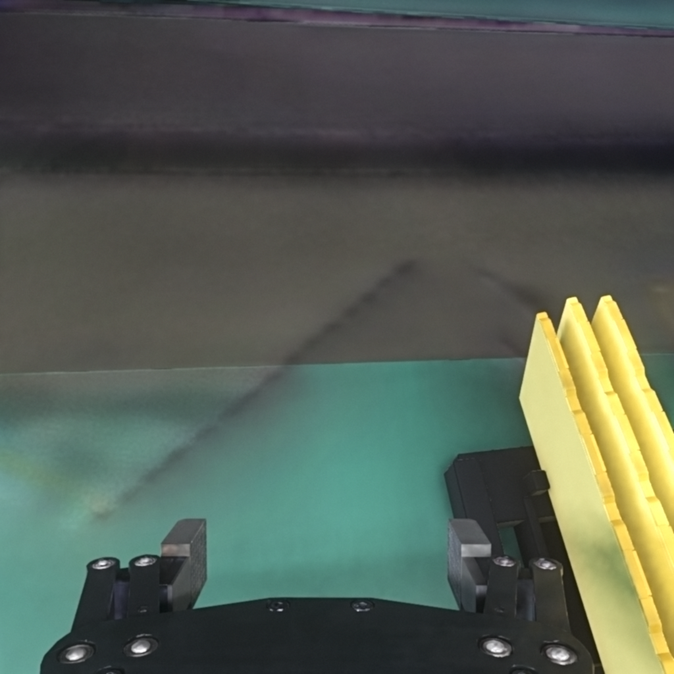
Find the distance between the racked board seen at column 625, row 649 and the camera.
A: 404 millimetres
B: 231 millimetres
B
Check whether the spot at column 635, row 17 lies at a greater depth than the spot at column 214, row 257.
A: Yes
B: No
A
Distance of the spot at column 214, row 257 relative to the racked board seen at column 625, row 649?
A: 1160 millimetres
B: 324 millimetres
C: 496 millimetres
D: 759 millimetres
B
